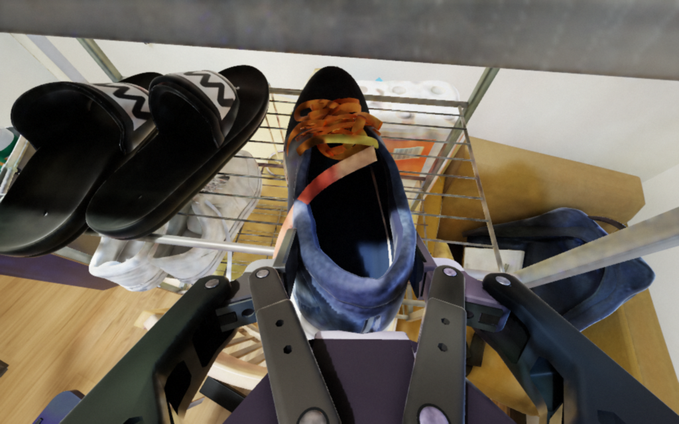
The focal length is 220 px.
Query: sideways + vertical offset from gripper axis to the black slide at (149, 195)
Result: 21.2 cm left, 1.1 cm down
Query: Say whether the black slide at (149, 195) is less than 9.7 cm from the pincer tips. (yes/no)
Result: no
